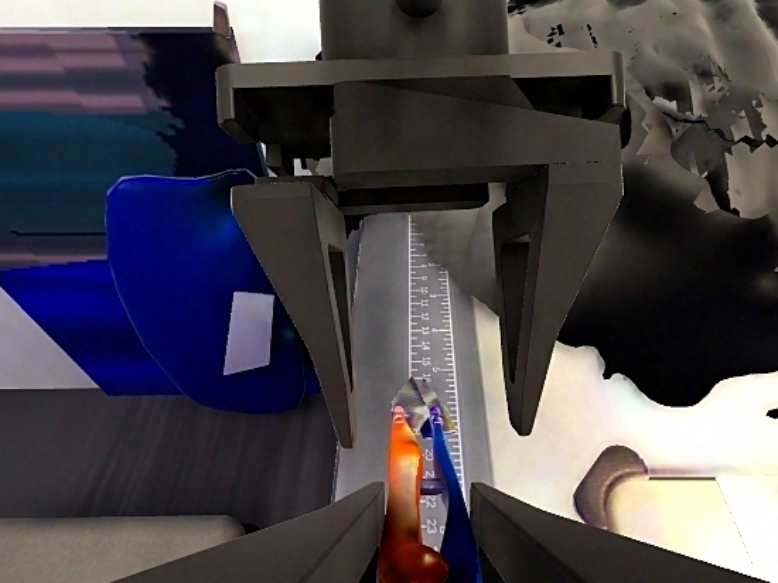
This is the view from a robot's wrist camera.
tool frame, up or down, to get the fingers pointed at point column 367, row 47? Up.
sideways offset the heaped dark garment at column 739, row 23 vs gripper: 23.4 centimeters right.
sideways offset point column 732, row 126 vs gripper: 20.0 centimeters right.
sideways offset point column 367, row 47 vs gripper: 1.5 centimeters left.
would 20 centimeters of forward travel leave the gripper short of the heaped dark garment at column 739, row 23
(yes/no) Yes.
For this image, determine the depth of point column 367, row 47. 12.0 centimeters.
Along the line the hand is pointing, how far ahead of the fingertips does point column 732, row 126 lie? 20.8 centimeters.
